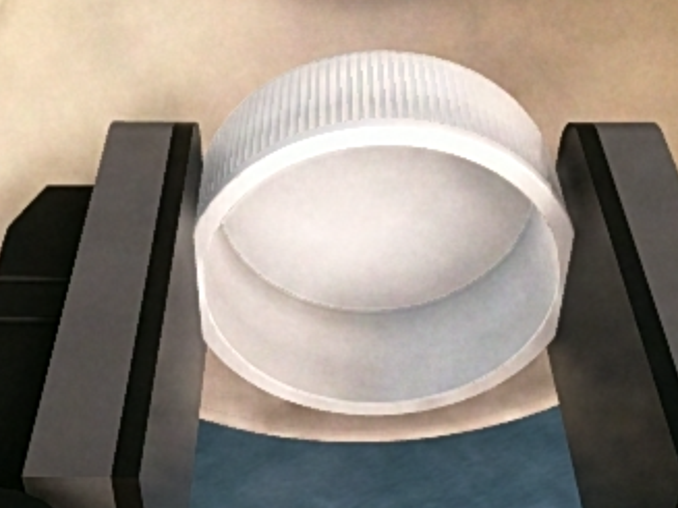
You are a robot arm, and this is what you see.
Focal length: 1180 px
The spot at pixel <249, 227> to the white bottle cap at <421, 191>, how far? 1.6 centimeters
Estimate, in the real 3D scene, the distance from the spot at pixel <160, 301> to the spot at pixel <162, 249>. 0.5 centimeters
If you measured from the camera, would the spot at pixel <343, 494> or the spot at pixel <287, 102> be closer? the spot at pixel <287, 102>
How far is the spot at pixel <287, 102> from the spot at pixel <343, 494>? 19.6 centimeters
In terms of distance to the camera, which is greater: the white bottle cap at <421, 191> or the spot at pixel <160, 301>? the white bottle cap at <421, 191>
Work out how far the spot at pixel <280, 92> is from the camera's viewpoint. 9.3 centimeters
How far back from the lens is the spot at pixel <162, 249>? 8.1 centimeters
